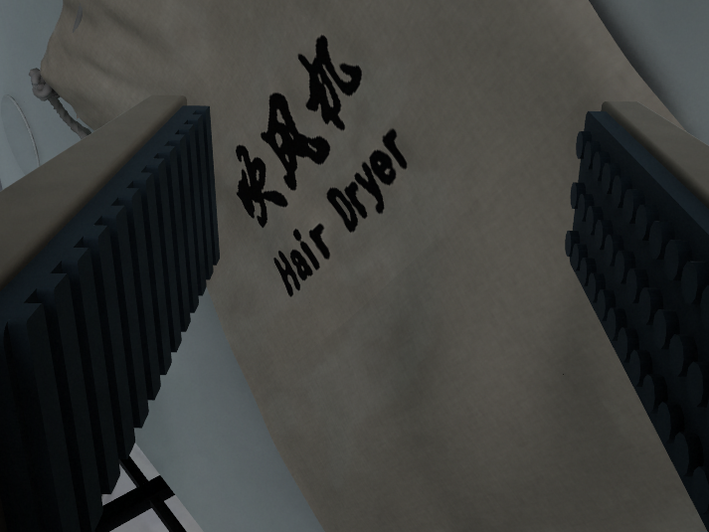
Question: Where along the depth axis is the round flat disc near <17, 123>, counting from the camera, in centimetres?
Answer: 56.6 centimetres from the camera.

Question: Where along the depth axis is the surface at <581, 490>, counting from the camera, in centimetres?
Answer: 23.3 centimetres from the camera.

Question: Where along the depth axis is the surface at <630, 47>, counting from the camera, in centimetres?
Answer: 17.9 centimetres from the camera.

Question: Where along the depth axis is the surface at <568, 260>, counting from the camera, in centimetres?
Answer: 20.4 centimetres from the camera.

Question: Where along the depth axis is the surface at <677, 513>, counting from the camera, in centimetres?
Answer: 21.1 centimetres from the camera.

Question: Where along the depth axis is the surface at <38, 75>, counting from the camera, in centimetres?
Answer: 40.0 centimetres from the camera.

